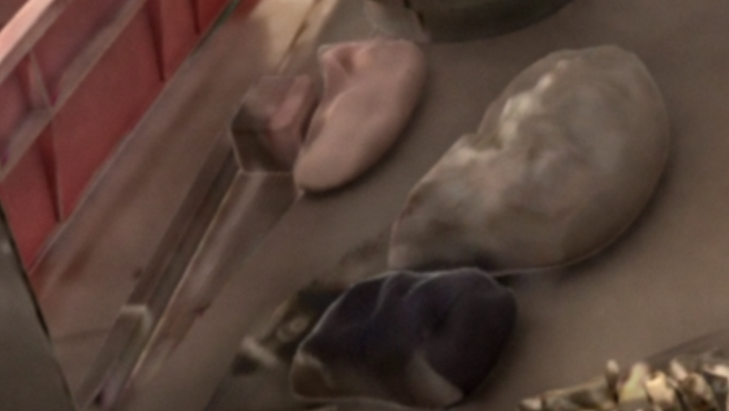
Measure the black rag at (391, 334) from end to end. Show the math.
Physical size ≈ 8.7 cm
Edge pixels: (316, 327), (508, 345)
Size in the image = sqrt((508 - 316)^2 + (345 - 327)^2) = 193 px
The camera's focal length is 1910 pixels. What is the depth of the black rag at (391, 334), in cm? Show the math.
Distance = focal length * physical size / size in the image = 1910 * 8.7 / 193 = 86.1 cm
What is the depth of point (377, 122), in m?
1.012
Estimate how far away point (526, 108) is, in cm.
95.6
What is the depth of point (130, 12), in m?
1.044
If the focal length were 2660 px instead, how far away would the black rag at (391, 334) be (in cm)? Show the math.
Distance = focal length * physical size / size in the image = 2660 * 8.7 / 193 = 119.9 cm
